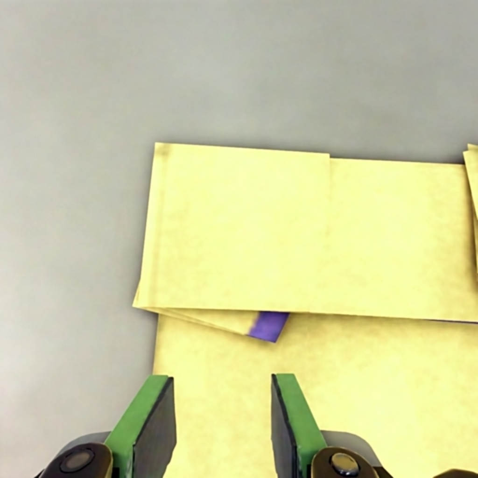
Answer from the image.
Determine if the end effector, advanced 7.8 centimetres along its pointing direction, would still be short of pixel x=57, y=6.
A: No
B: Yes
A
How much should the hand move in the plane at right angles to the fingers to point right at pixel x=57, y=6?
A: 11.0 centimetres to the left; 21.3 centimetres down
B: 11.0 centimetres to the left; 21.3 centimetres up
C: 11.0 centimetres to the right; 21.3 centimetres down
D: 11.0 centimetres to the right; 21.3 centimetres up
B
Looking at this photo, what's the depth of pixel x=75, y=159?
A: 14.4 centimetres
B: 51.8 centimetres
C: 27.3 centimetres
D: 7.6 centimetres
A
Which way should I jog the tool to line it up with pixel x=147, y=123, left or right?
A: right
B: left
B
